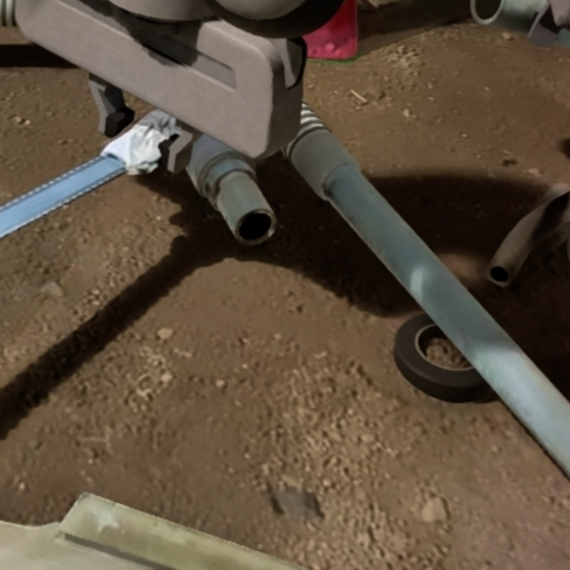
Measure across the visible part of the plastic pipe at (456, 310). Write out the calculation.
Physical size ≈ 2.9 cm
Edge pixels: (438, 327), (473, 296)
Size in the image = sqrt((473 - 438)^2 + (327 - 296)^2) = 47 px
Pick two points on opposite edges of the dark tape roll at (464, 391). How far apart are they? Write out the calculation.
Physical size ≈ 6.6 cm
Edge pixels: (399, 326), (466, 402)
Size in the image = sqrt((466 - 399)^2 + (402 - 326)^2) = 101 px
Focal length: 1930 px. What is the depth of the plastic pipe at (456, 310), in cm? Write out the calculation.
Distance = focal length * physical size / size in the image = 1930 * 2.9 / 47 = 119.1 cm
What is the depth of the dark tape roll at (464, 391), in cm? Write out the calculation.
Distance = focal length * physical size / size in the image = 1930 * 6.6 / 101 = 126.1 cm
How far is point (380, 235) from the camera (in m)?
1.270
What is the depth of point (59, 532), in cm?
106.7
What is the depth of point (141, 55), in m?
1.168
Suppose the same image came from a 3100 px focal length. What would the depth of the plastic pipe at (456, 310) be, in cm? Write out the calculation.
Distance = focal length * physical size / size in the image = 3100 * 2.9 / 47 = 191.3 cm
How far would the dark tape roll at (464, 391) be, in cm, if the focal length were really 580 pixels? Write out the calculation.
Distance = focal length * physical size / size in the image = 580 * 6.6 / 101 = 37.9 cm
